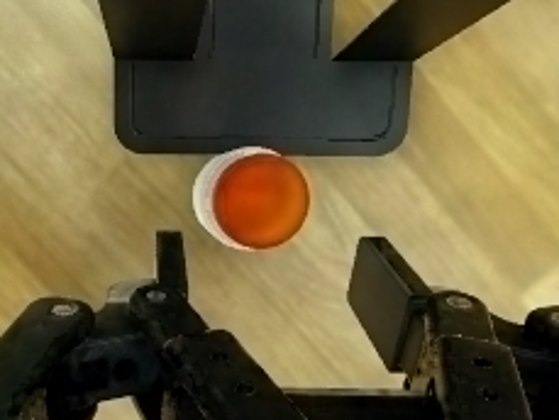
how far is the spot at pixel [208, 313] from the spot at pixel [32, 54] in real life
12.7 cm

Let me know the depth of the spot at pixel [460, 40].
26.3 cm

The spot at pixel [333, 169] to the spot at pixel [111, 135], how far?
9.1 cm

Report the depth value at the spot at pixel [496, 308].
26.8 cm

From the camera, how far is the spot at pixel [93, 409]?
11.6 cm

What's the spatial distance between the spot at pixel [93, 409] and the spot at pixel [460, 40]?
20.9 cm

